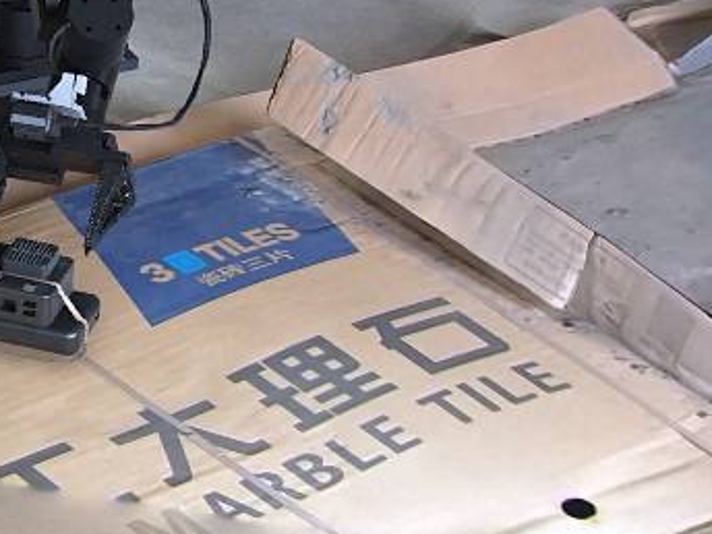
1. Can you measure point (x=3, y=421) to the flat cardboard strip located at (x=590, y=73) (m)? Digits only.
0.99
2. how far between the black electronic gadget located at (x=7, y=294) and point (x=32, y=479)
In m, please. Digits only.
0.21
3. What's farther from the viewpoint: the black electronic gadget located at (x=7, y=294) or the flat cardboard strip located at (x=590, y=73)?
flat cardboard strip
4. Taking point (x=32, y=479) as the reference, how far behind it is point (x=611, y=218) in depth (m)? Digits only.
0.64
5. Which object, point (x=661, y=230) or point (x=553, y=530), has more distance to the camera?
point (x=661, y=230)
